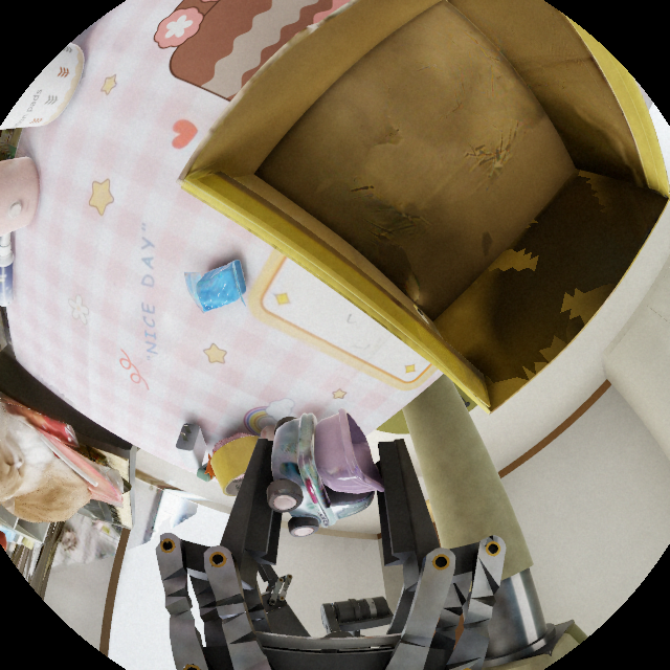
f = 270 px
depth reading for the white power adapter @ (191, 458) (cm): 29.5
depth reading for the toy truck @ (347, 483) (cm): 9.0
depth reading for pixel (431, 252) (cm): 21.2
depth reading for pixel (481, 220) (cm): 19.7
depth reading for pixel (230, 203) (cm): 8.9
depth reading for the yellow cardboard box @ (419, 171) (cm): 17.5
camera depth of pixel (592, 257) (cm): 13.1
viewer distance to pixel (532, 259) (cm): 18.1
